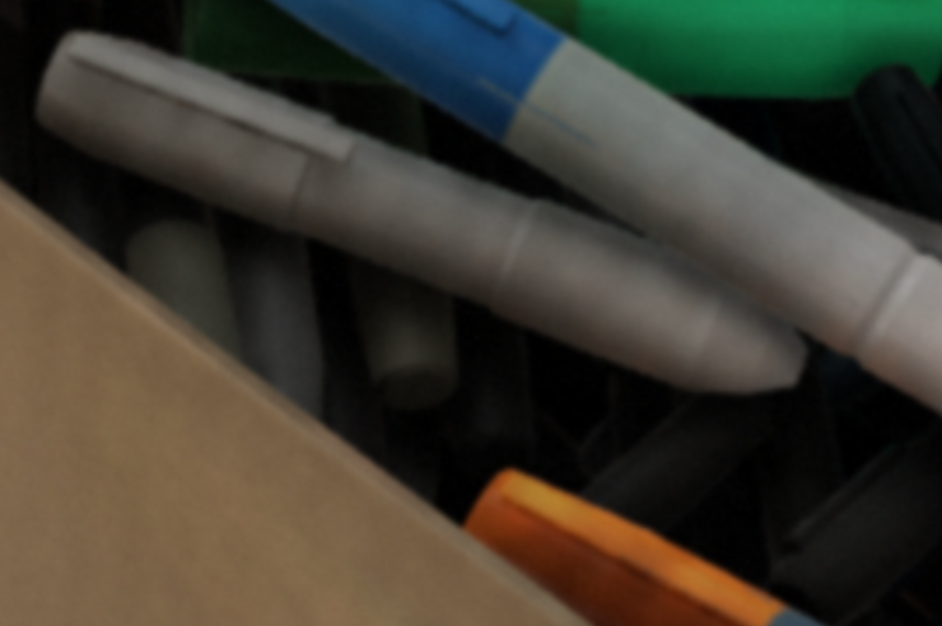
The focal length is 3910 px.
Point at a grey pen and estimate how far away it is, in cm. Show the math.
Location: (302, 169)
Endpoints: (46, 70), (801, 368)
Size in pixels = √((801 − 46)² + (368 − 70)²) = 812 px
Real size ≈ 8.2 cm
Depth = focal length × real size ÷ size in pixels = 3910 × 8.2 ÷ 812 = 39.5 cm
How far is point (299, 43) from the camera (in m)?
0.408
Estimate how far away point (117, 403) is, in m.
0.330
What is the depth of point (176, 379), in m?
0.320
